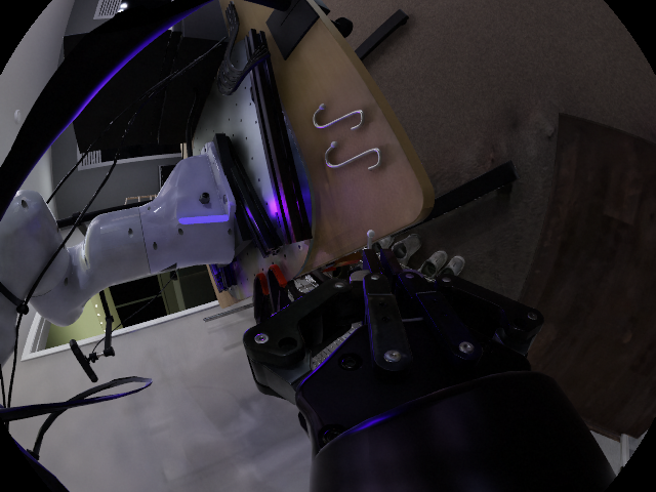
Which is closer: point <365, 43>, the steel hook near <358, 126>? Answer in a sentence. Out of point <365, 43> and the steel hook near <358, 126>, closest to the camera is the steel hook near <358, 126>.
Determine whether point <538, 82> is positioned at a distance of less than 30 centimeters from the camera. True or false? false
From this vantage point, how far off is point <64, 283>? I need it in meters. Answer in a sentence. The depth of point <64, 283> is 0.226 meters.
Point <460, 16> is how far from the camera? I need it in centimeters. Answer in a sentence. The z-distance from the camera to point <460, 16> is 71.0 centimeters.
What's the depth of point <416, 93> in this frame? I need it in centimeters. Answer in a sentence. The estimated depth of point <416, 93> from the camera is 101.2 centimeters.
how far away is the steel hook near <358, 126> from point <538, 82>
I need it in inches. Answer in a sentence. The estimated distance from the steel hook near <358, 126> to point <538, 82> is 40.1 inches.
